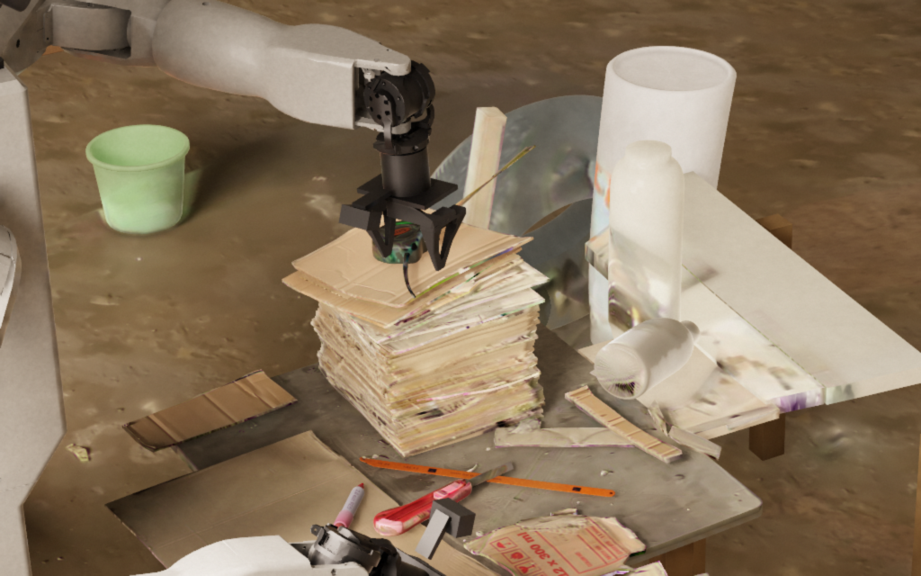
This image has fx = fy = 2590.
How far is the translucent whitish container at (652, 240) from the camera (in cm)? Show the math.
Physical size ~ 9.5 cm
Opposite edges: (609, 239), (682, 241)
Size in the image = sqrt((682 - 609)**2 + (241 - 239)**2) = 73 px
Distance from the camera = focal length * physical size / size in the image = 2590 * 9.5 / 73 = 337.1 cm
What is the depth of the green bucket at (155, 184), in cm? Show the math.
Physical size ~ 15.9 cm
Opposite edges: (96, 179), (184, 179)
Size in the image = 184 - 96 = 88 px
Distance from the camera = focal length * physical size / size in the image = 2590 * 15.9 / 88 = 468.0 cm
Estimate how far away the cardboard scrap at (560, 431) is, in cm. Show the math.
Physical size ~ 14.8 cm
Opposite edges: (494, 432), (613, 431)
Size in the image = sqrt((613 - 494)**2 + (432 - 431)**2) = 119 px
Distance from the camera = focal length * physical size / size in the image = 2590 * 14.8 / 119 = 322.1 cm
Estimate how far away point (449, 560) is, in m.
3.00
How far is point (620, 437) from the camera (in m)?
3.23
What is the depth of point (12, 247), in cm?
254.2
